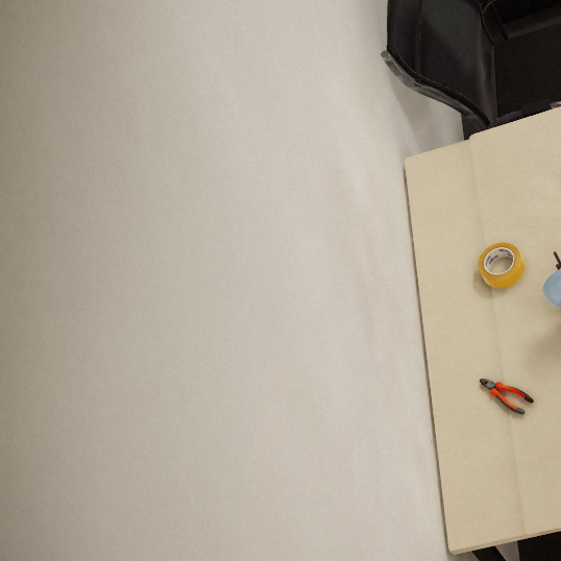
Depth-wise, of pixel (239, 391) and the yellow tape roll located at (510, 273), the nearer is pixel (239, 391).
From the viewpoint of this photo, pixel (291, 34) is 3.87 meters away.
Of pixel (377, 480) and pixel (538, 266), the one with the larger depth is pixel (538, 266).
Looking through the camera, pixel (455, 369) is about 4.18 meters away.
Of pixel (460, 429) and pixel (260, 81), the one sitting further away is pixel (460, 429).
